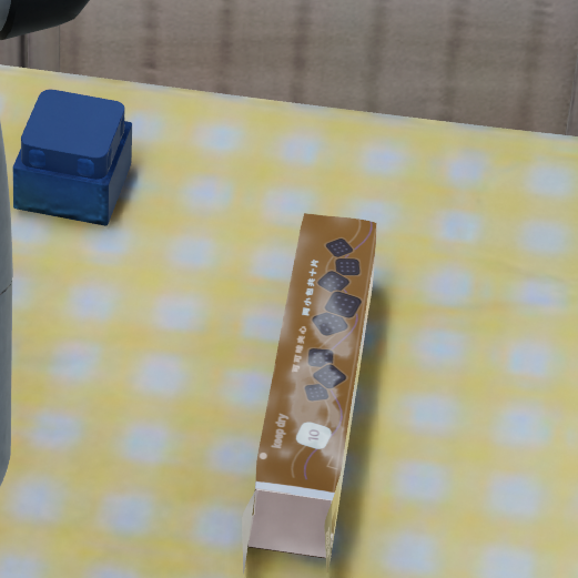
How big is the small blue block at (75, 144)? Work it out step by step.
Real size ≈ 8.1 cm
Opposite edges: (62, 217), (85, 95)
Size in the image = sqrt((85 - 62)^2 + (217 - 95)^2) = 124 px
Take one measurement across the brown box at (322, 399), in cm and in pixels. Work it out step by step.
Real size ≈ 5.0 cm
Opposite edges: (269, 391), (353, 404)
Size in the image = sqrt((353 - 269)^2 + (404 - 391)^2) = 85 px
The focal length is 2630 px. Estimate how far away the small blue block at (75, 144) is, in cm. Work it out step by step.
Depth = focal length * real size / size in the image = 2630 * 8.1 / 124 = 171.8 cm
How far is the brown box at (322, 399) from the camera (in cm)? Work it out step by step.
Depth = focal length * real size / size in the image = 2630 * 5.0 / 85 = 154.7 cm
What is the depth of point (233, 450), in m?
1.576
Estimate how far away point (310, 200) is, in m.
1.742
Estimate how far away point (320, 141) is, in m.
1.786
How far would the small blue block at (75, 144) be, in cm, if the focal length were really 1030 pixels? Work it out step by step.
Depth = focal length * real size / size in the image = 1030 * 8.1 / 124 = 67.3 cm
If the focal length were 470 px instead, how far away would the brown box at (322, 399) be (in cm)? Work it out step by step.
Depth = focal length * real size / size in the image = 470 * 5.0 / 85 = 27.6 cm
